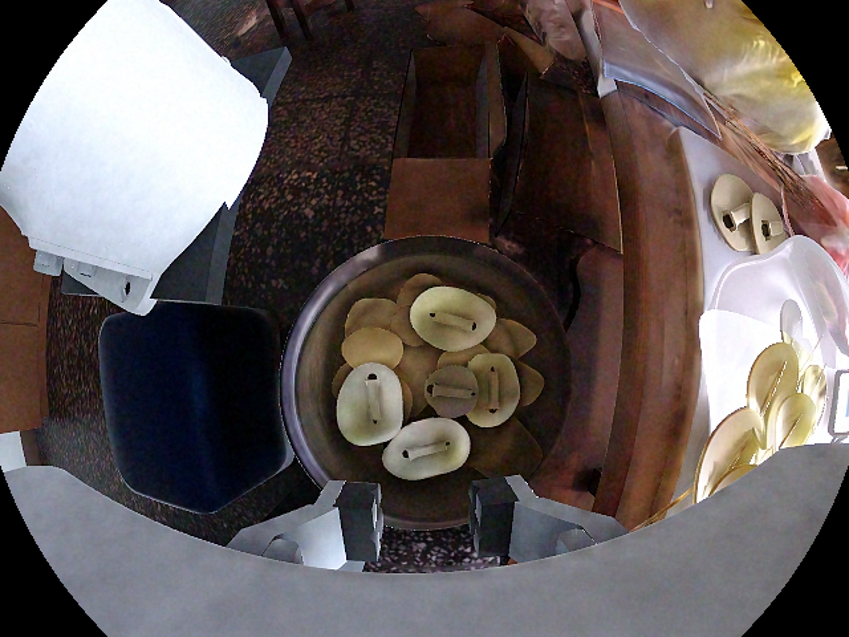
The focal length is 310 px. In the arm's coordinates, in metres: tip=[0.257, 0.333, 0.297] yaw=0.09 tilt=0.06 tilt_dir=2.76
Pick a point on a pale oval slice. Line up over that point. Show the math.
Pale oval slice: at (373, 405)
Going straight down, the gripper lands at: (431, 389)
Gap right in the image ≈ -0.055 m
Gap up in the image ≈ -0.013 m
Image right, in the arm's axes = (cos(yaw), sin(yaw)) = (cos(0.09), sin(0.09)) = (0.996, 0.090)
Image up, in the arm's axes = (-sin(yaw), cos(yaw)) = (-0.090, 0.996)
Move = gap right * image right + gap up * image up = -0.055 * (0.996, 0.090) + (-0.013) * (-0.090, 0.996) = (-0.054, -0.018) m
Target = tip + move = (0.257, 0.333) + (-0.054, -0.018) = (0.203, 0.315) m
Length of the move = sqrt((-0.054)^2 + (-0.018)^2) = 0.057 m
Lined up already (within 0.02 m)? 0.057 >= 0.02, so no
